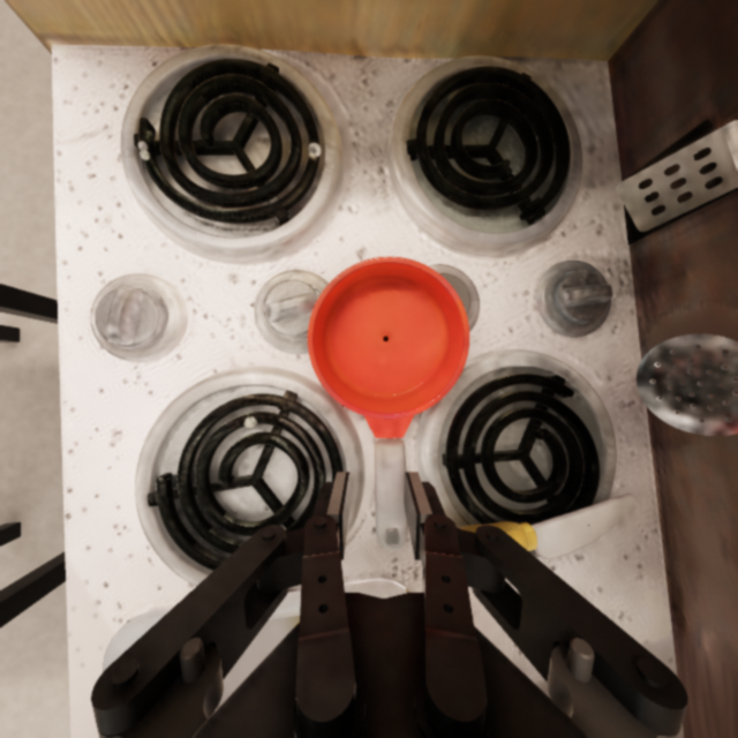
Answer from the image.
Operator: Determine the distance from the slotted spatula located at x=722, y=136 to the round metal strainer ladle located at x=718, y=426. Use millimeters.
Robot: 120 millimeters.
Operator: Is the point at x=309, y=264 nearer the camera than the round metal strainer ladle located at x=718, y=426, or is it the reverse?
Robot: The round metal strainer ladle located at x=718, y=426.
Operator: Find the distance between the point at x=57, y=495 and the camera. Use millimeters.
Robot: 723 millimeters.
Operator: How far does the knife located at x=605, y=513 lie from the point of view of this shot? Use millimeters.
Robot: 185 millimeters.
